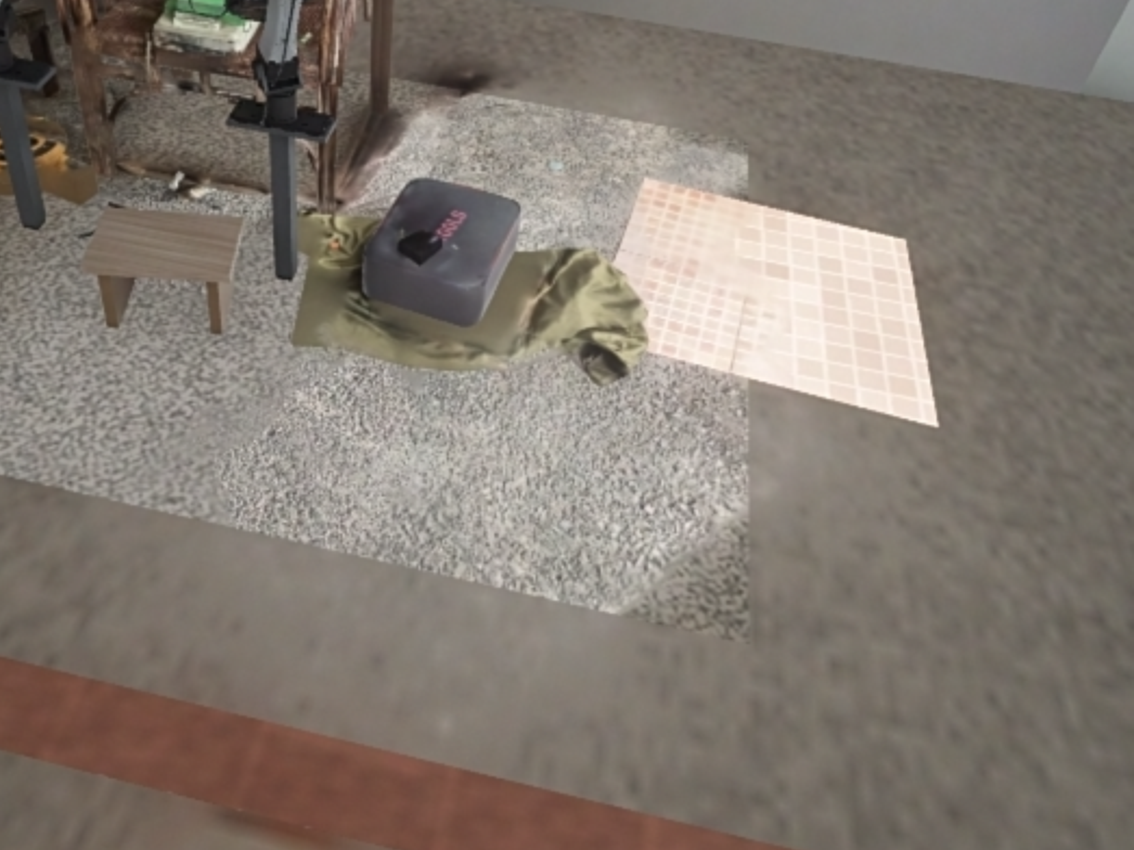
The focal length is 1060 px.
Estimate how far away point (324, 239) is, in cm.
251.7
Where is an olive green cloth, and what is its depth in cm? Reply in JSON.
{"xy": [593, 324], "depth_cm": 235.9}
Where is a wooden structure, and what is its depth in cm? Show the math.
Location: (144, 241)
Endpoints: (80, 265), (233, 276)
Size in pixels = √((233 - 80)² + (276 - 265)²) = 153 px
Actual size ≈ 30.6 cm
Distance from the camera = focal length · actual size / size in pixels = 1060 · 30.6 / 153 = 212.0 cm
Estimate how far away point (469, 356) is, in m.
2.270
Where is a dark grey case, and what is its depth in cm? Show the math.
Location: (473, 261)
Endpoints: (377, 228), (504, 268)
Size in pixels = √((504 - 377)² + (268 - 228)²) = 133 px
Actual size ≈ 29.7 cm
Distance from the camera = focal length · actual size / size in pixels = 1060 · 29.7 / 133 = 236.7 cm
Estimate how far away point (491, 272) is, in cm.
227.8
